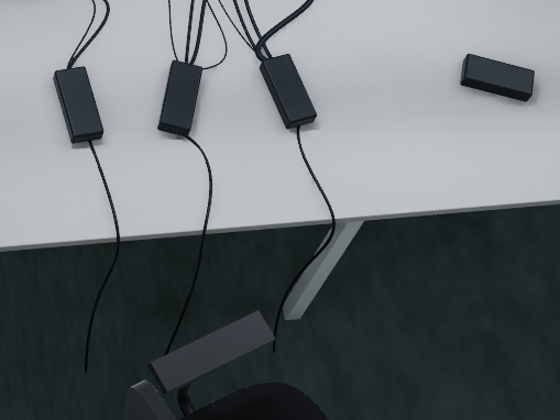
Q1. Tell me if the surface at (x=168, y=242) is nearer to the camera than 3 metres. (yes/no)
A1. No

Q2. Let me know the depth of the black block at (x=500, y=77). [metres] Digits only.
A2. 4.4

Q3. From this vantage point, how far off is the surface at (x=182, y=277), in metres? Digits only.
A3. 4.8

Q4. Could you tell me how far apart the surface at (x=402, y=405) and the black block at (x=500, y=77) really are, in metres? Digits only.
A4. 0.9

Q5. How far away does the surface at (x=531, y=307) sit from the point where this was shot, in metres? Digits only.
A5. 5.0

Q6. depth of the surface at (x=132, y=254)
[metres] Digits only.
A6. 4.8

Q7. Distance of the surface at (x=485, y=238) from the lens, in metres? Digits only.
A7. 5.1

Q8. Less than 2 metres from the camera: is that where the surface at (x=402, y=405) is? (yes/no)
A8. No

